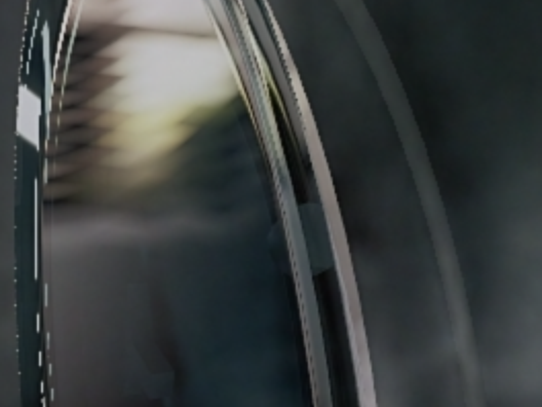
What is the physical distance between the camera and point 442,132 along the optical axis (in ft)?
0.24

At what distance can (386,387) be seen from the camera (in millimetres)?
90

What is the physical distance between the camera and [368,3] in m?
0.08

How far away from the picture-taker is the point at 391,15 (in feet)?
0.26

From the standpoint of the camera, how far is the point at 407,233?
0.279 ft

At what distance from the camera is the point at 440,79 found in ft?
0.24

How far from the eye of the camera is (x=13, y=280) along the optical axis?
281 millimetres
